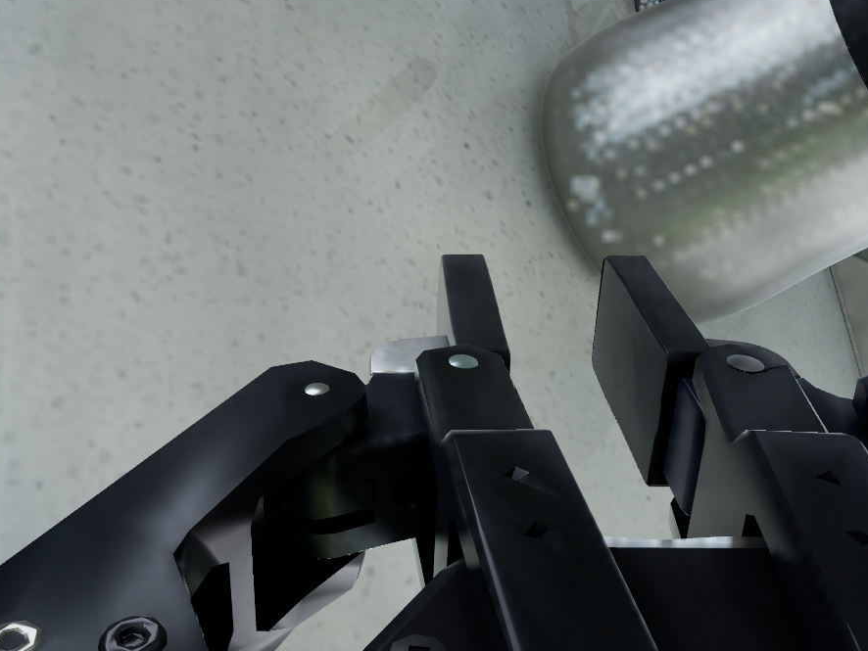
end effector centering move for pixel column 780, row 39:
136 mm right and 2 mm up
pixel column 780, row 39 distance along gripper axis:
242 mm
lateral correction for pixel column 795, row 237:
Right
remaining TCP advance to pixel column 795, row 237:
235 mm
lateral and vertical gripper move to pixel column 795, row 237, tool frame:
152 mm right and 79 mm down
